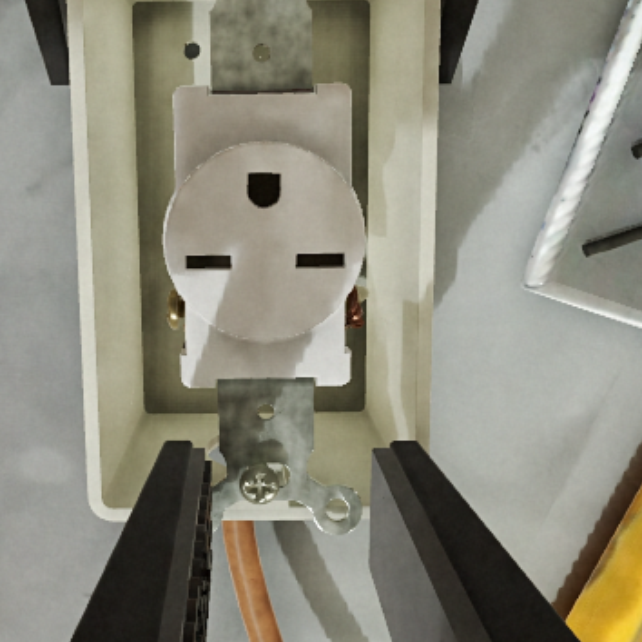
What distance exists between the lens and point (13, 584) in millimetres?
188

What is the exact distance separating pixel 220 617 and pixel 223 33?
0.144 meters

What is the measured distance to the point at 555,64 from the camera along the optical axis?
17.5 cm

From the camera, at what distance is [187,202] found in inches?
4.58

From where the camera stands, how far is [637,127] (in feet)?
0.572

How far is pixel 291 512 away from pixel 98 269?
0.055 meters

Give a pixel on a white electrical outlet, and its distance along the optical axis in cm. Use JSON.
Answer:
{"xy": [285, 238], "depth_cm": 11.9}

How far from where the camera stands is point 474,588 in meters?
0.081

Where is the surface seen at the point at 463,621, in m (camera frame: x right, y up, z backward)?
(0.013, -0.029, -0.077)

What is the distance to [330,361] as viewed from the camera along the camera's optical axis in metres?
0.129

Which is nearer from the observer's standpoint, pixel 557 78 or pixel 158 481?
pixel 158 481

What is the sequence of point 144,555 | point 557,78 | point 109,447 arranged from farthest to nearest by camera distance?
point 557,78 > point 109,447 > point 144,555

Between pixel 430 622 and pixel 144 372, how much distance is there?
4.28 inches

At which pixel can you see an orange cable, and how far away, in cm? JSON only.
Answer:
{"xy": [243, 544], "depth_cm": 16.7}

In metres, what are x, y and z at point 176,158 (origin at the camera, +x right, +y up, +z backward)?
(-0.024, 0.026, -0.119)

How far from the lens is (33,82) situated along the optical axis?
163 millimetres

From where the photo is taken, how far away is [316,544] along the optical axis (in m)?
0.194

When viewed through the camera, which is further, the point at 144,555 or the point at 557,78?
the point at 557,78

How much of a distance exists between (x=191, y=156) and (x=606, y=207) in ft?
0.339
